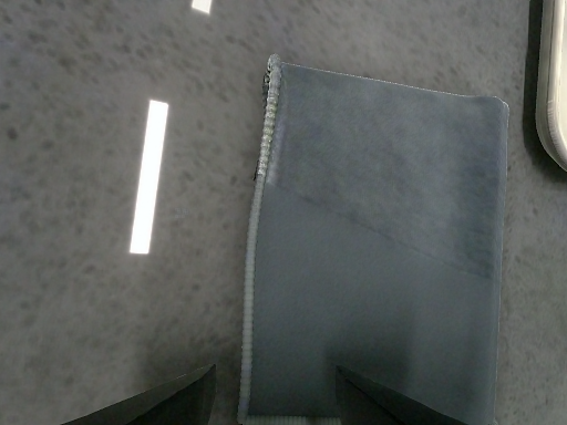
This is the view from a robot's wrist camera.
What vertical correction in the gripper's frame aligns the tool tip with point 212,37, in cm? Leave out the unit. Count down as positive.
-12.5
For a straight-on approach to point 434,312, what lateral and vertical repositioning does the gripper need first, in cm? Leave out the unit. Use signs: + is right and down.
+7.5, -0.4
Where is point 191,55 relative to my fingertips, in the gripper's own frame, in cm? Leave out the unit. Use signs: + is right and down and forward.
-3.5, -11.6, +2.0
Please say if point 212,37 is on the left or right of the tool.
left
